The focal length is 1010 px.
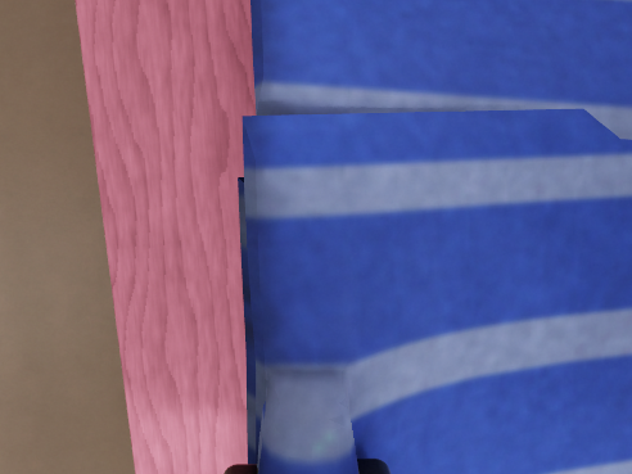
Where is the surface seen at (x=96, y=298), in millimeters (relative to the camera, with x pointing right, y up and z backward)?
(-70, -20, -321)

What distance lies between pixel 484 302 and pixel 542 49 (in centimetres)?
4.1

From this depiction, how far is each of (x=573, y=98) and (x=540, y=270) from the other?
1.08 inches

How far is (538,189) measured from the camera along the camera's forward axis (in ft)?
0.52

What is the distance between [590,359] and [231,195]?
80 millimetres

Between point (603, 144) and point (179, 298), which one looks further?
point (179, 298)

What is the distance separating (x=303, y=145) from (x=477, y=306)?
0.04 meters

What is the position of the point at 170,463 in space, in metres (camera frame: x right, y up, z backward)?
(-0.032, -0.049, -0.219)

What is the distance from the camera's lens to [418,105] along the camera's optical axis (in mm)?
152

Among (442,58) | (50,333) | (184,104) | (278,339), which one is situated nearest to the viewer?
(278,339)

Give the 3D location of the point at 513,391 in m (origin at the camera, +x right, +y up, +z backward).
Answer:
(0.031, -0.024, -0.160)

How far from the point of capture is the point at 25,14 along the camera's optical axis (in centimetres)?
30.3

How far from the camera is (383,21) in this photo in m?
0.16

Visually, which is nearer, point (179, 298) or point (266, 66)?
point (266, 66)

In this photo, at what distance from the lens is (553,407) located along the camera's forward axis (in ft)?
0.54

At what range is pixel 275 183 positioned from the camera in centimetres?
13.9

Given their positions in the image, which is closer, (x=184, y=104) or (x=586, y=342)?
(x=586, y=342)

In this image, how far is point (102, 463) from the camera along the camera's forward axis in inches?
13.07

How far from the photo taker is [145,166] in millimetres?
206

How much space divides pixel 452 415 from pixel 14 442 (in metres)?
0.22

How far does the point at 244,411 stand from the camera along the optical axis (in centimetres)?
21.7

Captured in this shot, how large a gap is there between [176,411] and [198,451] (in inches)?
0.40

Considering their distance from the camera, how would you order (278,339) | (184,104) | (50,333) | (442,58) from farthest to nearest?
(50,333) → (184,104) → (442,58) → (278,339)
